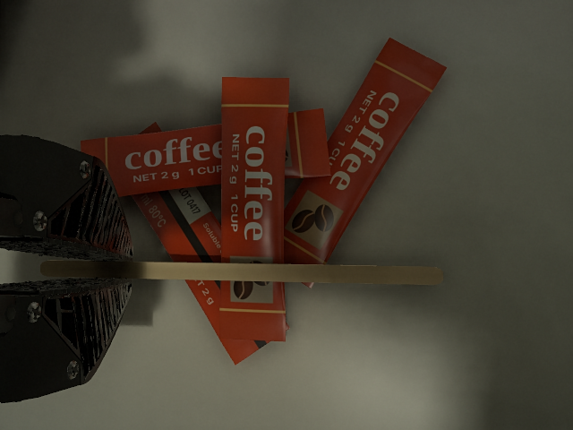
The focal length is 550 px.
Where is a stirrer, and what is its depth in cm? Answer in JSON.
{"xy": [166, 271], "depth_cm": 18.9}
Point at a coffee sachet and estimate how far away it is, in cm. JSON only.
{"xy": [386, 107], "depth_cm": 20.6}
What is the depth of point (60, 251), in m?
0.159
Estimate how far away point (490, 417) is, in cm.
19.3
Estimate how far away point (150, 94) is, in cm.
22.7
